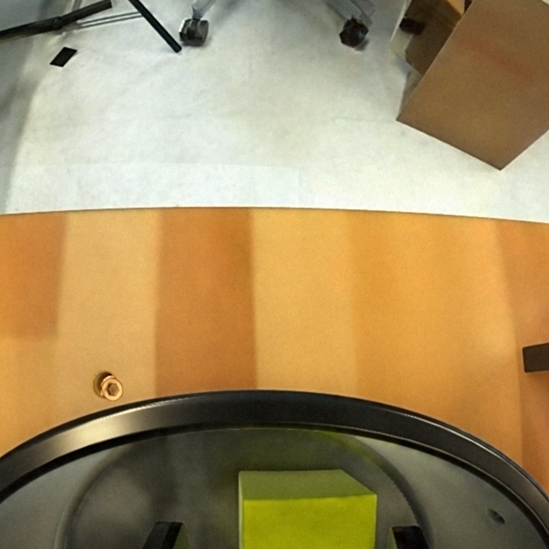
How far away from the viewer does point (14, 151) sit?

72.5 centimeters

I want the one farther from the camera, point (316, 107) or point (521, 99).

point (316, 107)

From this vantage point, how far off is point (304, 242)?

12.5 centimeters

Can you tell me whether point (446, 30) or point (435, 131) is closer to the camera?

point (446, 30)

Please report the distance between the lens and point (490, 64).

60.5 centimeters

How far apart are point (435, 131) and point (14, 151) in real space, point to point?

93.1 centimeters

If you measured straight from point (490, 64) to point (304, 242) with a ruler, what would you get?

72.2 centimeters

